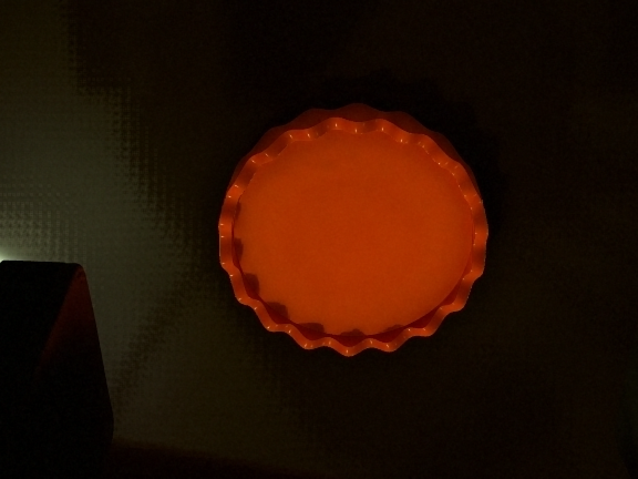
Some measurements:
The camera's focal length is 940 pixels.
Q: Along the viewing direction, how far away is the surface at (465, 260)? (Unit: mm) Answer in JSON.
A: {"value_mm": 113}
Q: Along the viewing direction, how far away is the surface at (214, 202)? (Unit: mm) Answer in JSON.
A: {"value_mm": 115}
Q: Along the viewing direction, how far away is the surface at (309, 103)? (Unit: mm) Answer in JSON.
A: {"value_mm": 108}
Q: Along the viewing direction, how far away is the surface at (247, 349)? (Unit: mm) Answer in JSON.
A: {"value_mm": 125}
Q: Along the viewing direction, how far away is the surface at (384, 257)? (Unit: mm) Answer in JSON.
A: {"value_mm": 113}
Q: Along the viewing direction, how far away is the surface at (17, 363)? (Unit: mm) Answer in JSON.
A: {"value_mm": 70}
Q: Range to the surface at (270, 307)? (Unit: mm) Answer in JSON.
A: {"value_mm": 117}
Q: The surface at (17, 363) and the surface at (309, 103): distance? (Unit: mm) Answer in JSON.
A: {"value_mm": 50}
